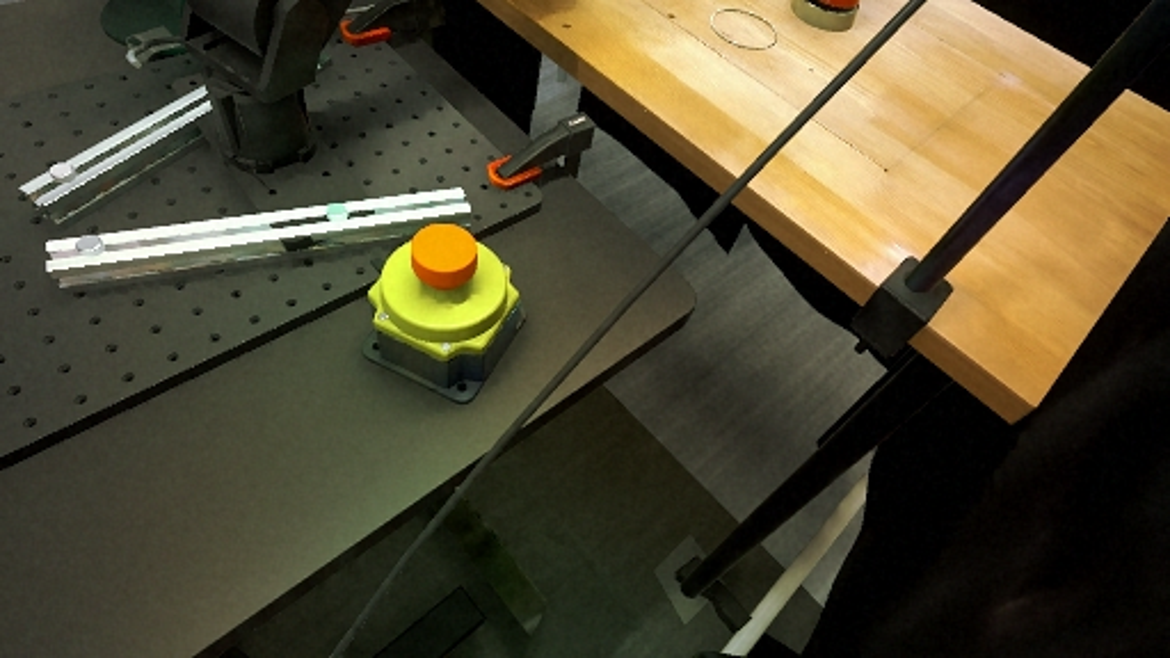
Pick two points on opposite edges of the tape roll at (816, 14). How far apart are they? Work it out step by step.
Physical span ≈ 6.9 cm
Opposite edges: (795, 14), (854, 19)
Span in pixels = √((854 − 795)² + (19 − 14)²) = 59 px
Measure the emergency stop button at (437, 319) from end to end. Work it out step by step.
Physical span ≈ 10.1 cm
Opposite edges: (402, 376), (484, 246)
Span in pixels = √((484 − 402)² + (376 − 246)²) = 154 px
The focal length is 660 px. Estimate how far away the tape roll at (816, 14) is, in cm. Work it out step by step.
Depth = focal length × physical span / span in pixels = 660 × 6.9 / 59 = 77.2 cm
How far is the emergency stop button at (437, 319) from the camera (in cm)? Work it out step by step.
Depth = focal length × physical span / span in pixels = 660 × 10.1 / 154 = 43.3 cm
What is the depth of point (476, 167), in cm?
55.1
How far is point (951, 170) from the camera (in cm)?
66.3
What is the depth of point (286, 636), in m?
1.078
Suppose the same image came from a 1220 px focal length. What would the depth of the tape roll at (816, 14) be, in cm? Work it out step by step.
Depth = focal length × physical span / span in pixels = 1220 × 6.9 / 59 = 142.7 cm
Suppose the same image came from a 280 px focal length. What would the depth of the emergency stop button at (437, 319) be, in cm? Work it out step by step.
Depth = focal length × physical span / span in pixels = 280 × 10.1 / 154 = 18.4 cm
